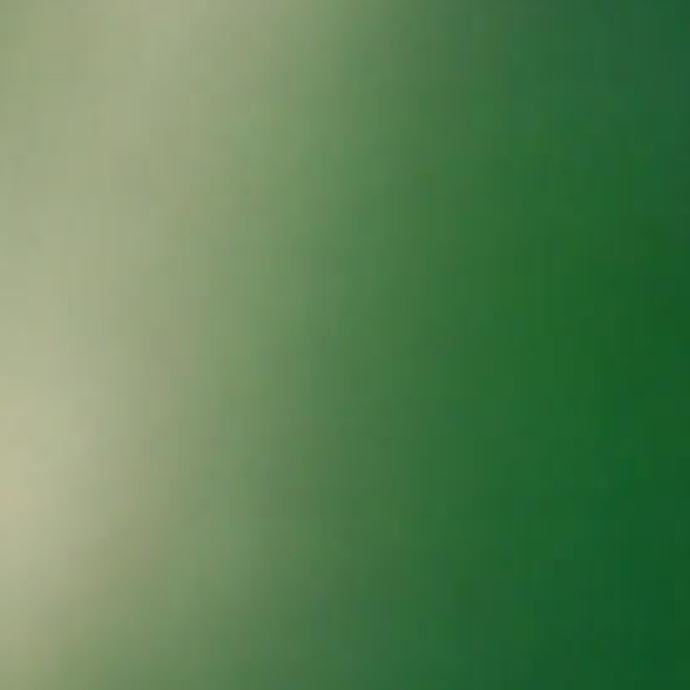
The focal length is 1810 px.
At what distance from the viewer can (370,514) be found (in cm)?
13.1

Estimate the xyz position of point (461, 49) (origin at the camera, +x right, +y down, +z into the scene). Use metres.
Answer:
(0.010, -0.024, 0.148)

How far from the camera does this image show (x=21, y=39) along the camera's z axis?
0.489 ft

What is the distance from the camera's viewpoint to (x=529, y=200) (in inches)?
5.60

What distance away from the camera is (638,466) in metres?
0.13

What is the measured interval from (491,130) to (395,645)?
43 mm

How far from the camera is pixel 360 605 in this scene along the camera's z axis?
129mm

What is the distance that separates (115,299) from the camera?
0.14 meters

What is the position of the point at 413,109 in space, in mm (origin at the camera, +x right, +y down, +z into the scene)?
(5, -19, 146)

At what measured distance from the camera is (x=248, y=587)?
0.424ft

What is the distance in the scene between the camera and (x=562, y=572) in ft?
0.42

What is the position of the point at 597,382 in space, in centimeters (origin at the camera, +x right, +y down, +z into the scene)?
(1.9, 0.3, 13.6)

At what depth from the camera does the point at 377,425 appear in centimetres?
13.4

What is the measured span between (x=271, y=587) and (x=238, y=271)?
0.083ft
